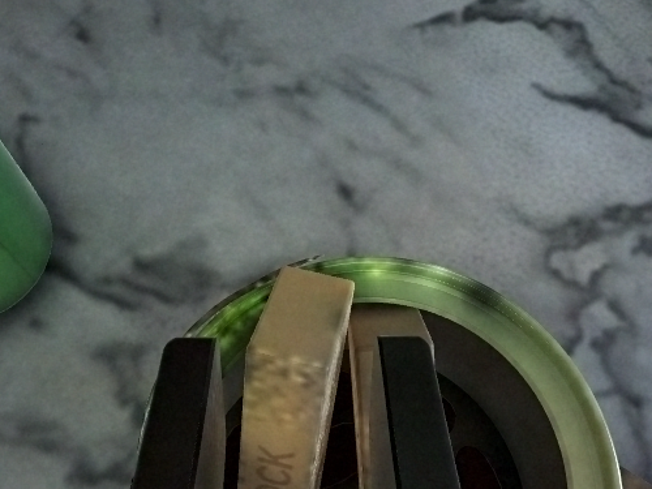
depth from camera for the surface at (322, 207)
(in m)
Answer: 0.230 m from the camera.
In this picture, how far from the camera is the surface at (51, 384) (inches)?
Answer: Close to 8.1 in.
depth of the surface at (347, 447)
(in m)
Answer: I'd say 0.190 m.
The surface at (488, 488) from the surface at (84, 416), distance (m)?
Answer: 0.107 m
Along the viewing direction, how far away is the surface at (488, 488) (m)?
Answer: About 0.187 m from the camera.
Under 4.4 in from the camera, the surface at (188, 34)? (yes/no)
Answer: no
